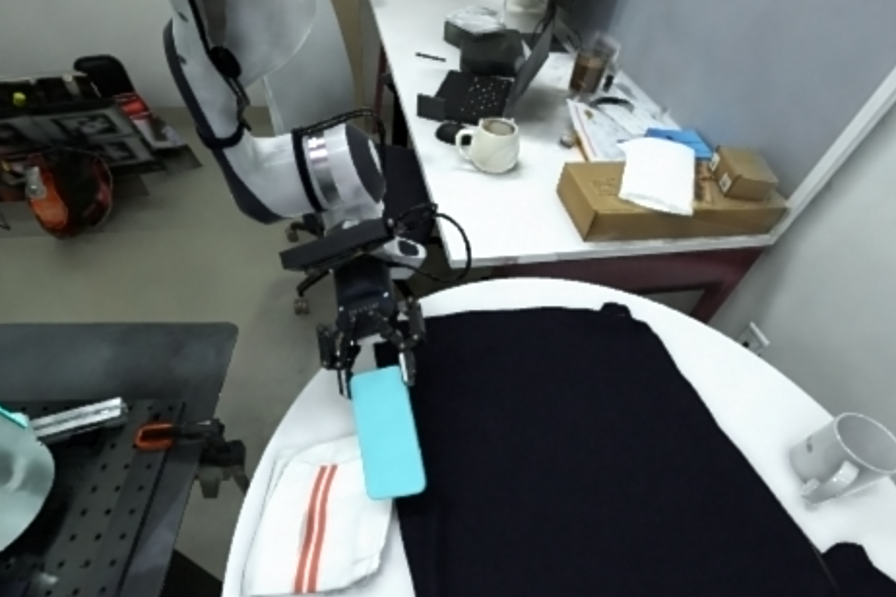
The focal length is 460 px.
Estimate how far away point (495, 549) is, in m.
0.556
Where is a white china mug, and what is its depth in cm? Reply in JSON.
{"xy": [836, 458], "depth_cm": 59.3}
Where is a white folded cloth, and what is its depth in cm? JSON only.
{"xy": [324, 526], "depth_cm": 53.9}
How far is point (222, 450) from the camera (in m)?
0.611
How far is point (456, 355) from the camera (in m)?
0.739
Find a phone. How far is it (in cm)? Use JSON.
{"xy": [392, 460], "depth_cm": 51.2}
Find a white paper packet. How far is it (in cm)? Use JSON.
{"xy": [654, 179], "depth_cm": 95.9}
